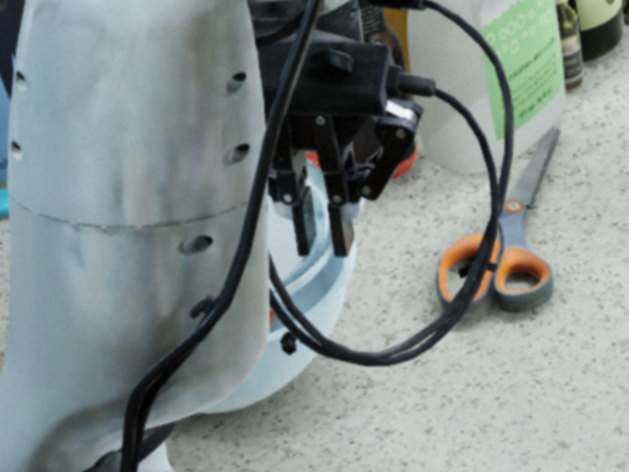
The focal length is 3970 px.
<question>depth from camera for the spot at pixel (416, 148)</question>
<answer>From where the picture was taken, the spot at pixel (416, 148) is about 2.58m away.</answer>
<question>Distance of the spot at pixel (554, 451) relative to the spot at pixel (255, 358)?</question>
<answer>The Euclidean distance from the spot at pixel (255, 358) to the spot at pixel (554, 451) measures 0.64m.</answer>
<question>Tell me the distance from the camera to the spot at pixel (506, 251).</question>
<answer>The scene depth at the spot at pixel (506, 251) is 2.45m.</answer>
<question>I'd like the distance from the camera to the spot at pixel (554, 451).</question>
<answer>Judging by eye, the spot at pixel (554, 451) is 2.30m from the camera.</answer>
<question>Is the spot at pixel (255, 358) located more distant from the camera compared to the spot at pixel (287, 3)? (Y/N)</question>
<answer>N</answer>
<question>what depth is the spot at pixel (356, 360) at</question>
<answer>From where the picture was taken, the spot at pixel (356, 360) is about 2.13m away.</answer>
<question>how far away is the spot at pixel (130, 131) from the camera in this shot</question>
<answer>The depth of the spot at pixel (130, 131) is 1.61m.</answer>
